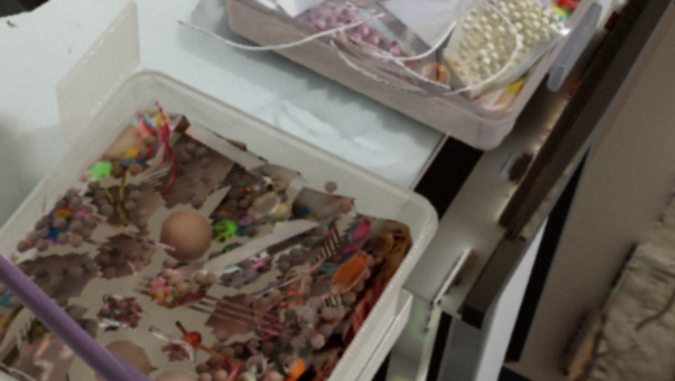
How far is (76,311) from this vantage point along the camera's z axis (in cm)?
63.8

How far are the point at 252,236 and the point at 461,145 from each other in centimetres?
46.2

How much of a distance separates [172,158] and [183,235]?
4.8cm

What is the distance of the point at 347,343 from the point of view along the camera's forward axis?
65.1 cm

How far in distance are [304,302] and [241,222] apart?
0.179 ft

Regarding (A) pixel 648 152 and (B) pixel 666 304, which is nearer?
(B) pixel 666 304

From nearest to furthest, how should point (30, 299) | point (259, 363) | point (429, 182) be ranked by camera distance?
point (30, 299)
point (259, 363)
point (429, 182)

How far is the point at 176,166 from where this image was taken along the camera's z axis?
2.289 feet

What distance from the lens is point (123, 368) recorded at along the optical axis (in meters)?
0.338

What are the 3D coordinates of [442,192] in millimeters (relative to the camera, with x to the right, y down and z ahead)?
(81, 2, 1175)

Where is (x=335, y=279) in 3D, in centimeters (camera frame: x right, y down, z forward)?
(-0.1, 3.8, 64.8)

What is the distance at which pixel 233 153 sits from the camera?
0.697 meters

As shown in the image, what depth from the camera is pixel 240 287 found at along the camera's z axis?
0.664m

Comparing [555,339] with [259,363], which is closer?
[259,363]

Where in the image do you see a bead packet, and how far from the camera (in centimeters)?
(482, 55), 71.9 centimeters

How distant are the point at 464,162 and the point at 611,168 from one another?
80.9cm

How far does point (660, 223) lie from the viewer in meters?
1.860

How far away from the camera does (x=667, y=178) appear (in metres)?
1.902
